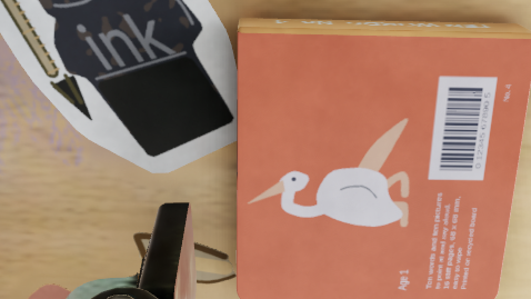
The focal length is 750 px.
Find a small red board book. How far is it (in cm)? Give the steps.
Location: (373, 221)
Edge pixels: (236, 161), (517, 165)
Apparent size = √((517 - 236)² + (165 - 161)²) = 281 px
True size ≈ 6.8 cm
Depth = focal length · true size / apparent size = 750 · 6.8 / 281 = 18.1 cm
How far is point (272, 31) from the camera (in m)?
0.168
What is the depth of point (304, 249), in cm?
19.0
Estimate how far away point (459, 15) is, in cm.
18.3
